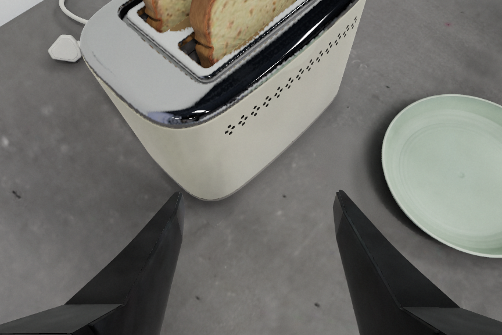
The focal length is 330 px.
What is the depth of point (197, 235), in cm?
37.3
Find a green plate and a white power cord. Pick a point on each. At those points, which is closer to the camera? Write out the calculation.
Green plate: pixel (462, 164), depth ≈ 39.4 cm
White power cord: pixel (66, 47), depth ≈ 46.6 cm
Compare the depths: 39.4 < 46.6
Closer: green plate
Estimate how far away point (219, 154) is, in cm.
28.2
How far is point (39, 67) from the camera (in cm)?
48.5
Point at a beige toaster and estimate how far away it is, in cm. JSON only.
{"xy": [293, 75], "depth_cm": 27.4}
